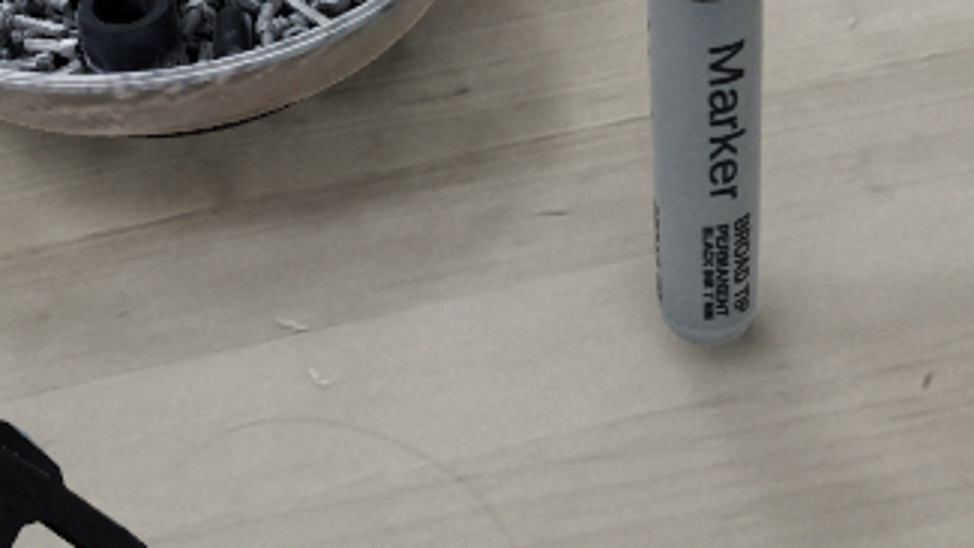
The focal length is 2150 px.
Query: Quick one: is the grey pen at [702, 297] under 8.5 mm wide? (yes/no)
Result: no
